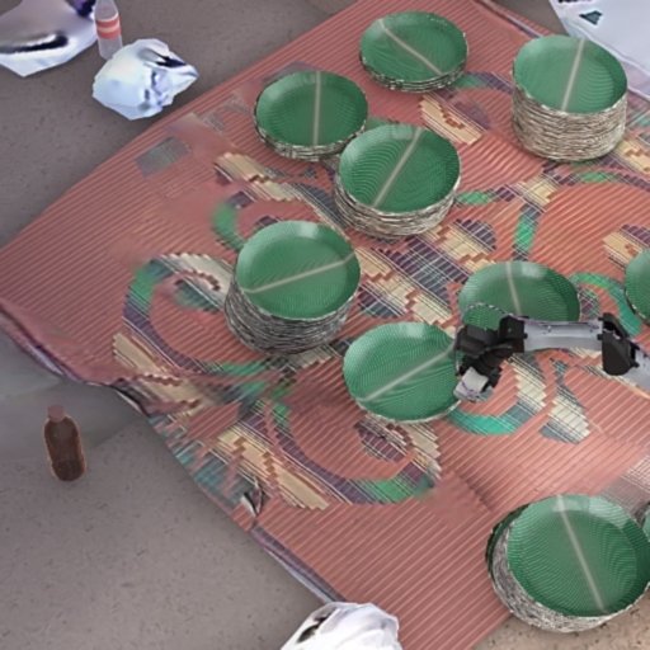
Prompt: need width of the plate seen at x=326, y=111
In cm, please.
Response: 32 cm

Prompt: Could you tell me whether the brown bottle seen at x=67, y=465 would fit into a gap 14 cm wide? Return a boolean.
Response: true

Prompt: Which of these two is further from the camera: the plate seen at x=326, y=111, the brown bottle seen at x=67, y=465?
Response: the plate

